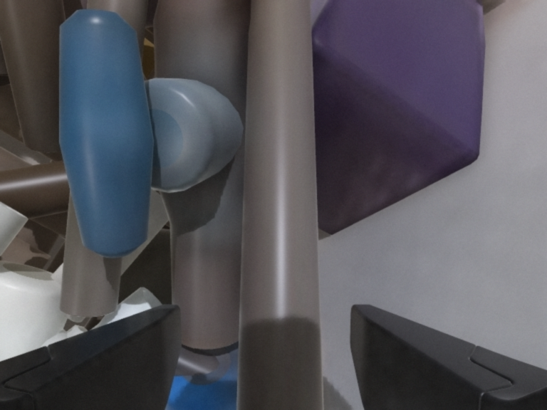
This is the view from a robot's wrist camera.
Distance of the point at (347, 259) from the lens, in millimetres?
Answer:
approximately 190 millimetres
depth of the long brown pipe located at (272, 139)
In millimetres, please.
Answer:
approximately 112 millimetres
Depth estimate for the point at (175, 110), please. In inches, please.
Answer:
approximately 4.5 inches
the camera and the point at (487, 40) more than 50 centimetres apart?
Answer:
no
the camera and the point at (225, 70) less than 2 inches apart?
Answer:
no
